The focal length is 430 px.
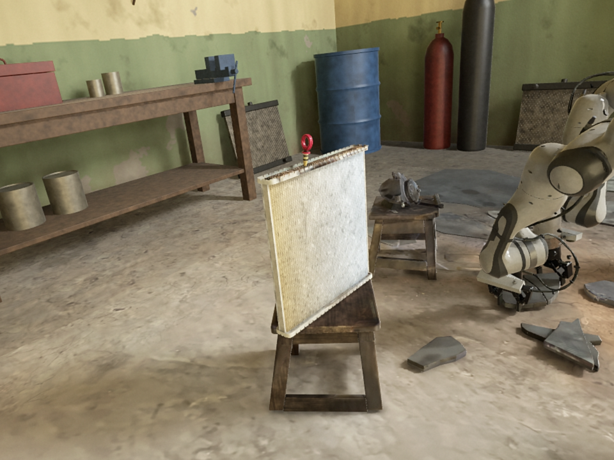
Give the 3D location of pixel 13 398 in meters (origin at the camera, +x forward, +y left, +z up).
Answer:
(1.268, 0.896, -0.514)

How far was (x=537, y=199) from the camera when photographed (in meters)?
1.09

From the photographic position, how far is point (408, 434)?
105.9 cm

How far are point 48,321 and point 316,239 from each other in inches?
49.85

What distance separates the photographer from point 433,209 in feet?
5.59

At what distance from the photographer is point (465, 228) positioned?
2179 millimetres

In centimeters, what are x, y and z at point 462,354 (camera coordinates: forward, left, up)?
(129.4, -45.4, -36.4)

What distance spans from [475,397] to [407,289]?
0.57 meters

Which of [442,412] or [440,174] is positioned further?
[440,174]

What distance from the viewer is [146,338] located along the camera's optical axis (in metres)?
1.51

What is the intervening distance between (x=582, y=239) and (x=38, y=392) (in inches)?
86.15

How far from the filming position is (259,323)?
1545mm

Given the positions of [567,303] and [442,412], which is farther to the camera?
[567,303]

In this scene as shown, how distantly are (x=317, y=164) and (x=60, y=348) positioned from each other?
3.868ft

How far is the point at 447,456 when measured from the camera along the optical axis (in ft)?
3.27

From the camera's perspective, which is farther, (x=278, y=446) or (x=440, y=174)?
(x=440, y=174)

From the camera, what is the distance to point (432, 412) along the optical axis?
1.12 metres
